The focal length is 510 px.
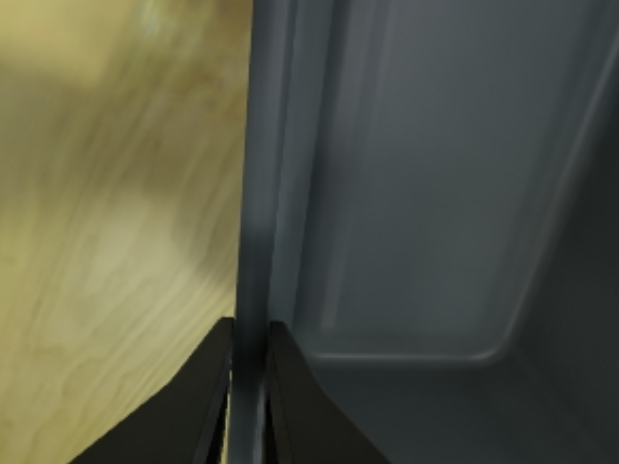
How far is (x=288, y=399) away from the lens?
7.8 cm

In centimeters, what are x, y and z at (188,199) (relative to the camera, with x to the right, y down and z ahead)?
(-6.3, -1.7, 25.4)

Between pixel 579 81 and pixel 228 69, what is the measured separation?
5.41 inches

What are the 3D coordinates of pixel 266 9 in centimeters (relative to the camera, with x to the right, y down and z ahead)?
(-0.7, -3.3, 7.5)

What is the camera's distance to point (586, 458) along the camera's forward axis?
17.4 centimetres

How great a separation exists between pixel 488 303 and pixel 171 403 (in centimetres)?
14.3

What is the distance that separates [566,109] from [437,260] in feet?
0.195

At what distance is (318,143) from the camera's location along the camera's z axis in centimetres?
14.7

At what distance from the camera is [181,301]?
0.946 ft

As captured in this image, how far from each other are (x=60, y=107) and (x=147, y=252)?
0.282ft

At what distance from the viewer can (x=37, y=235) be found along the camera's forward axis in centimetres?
25.5

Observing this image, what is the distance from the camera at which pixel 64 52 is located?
21.1cm

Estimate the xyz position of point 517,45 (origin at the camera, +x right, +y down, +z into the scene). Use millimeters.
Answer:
(56, -51, 142)

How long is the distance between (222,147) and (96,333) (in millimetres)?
141

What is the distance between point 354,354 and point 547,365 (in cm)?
6.6

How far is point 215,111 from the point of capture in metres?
0.232

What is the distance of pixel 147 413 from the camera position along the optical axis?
6.9 cm

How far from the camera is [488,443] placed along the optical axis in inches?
7.13
